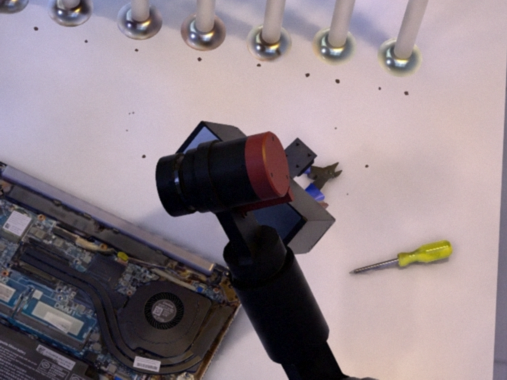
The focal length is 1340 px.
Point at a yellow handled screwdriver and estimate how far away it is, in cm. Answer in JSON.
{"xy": [441, 249], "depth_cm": 141.3}
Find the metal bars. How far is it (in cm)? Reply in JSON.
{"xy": [393, 56], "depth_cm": 152.8}
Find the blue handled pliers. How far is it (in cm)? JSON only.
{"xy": [324, 175], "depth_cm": 145.5}
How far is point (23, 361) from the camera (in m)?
1.316
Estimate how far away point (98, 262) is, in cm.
137.5
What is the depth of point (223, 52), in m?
1.526
